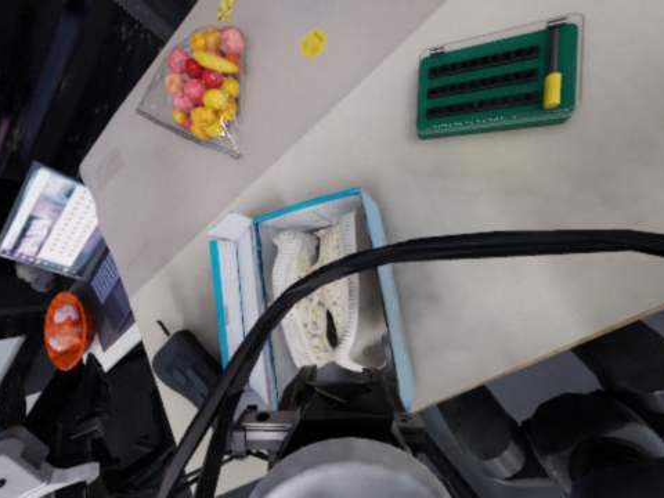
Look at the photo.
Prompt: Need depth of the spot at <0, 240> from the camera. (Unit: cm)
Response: It's 72.6 cm away.

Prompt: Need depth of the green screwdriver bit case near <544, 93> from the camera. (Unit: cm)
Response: It's 26.2 cm away.

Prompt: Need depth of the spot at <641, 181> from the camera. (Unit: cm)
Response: It's 25.3 cm away.

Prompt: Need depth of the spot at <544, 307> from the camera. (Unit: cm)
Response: It's 27.7 cm away.

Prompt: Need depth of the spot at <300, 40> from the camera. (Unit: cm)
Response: It's 41.4 cm away.

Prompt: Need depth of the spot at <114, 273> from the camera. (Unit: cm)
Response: It's 80.8 cm away.

